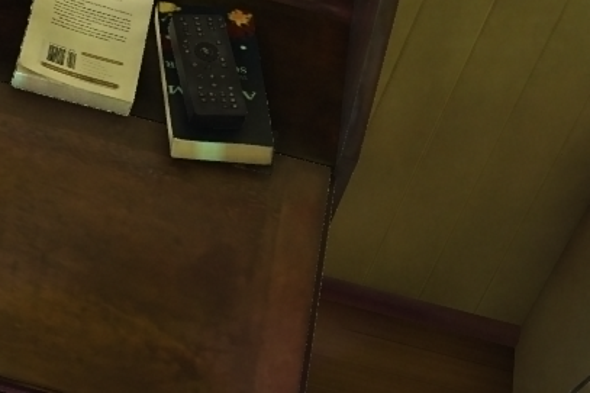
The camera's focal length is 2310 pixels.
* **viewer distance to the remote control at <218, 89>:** 7.8 ft
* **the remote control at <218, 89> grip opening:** 0.2 ft
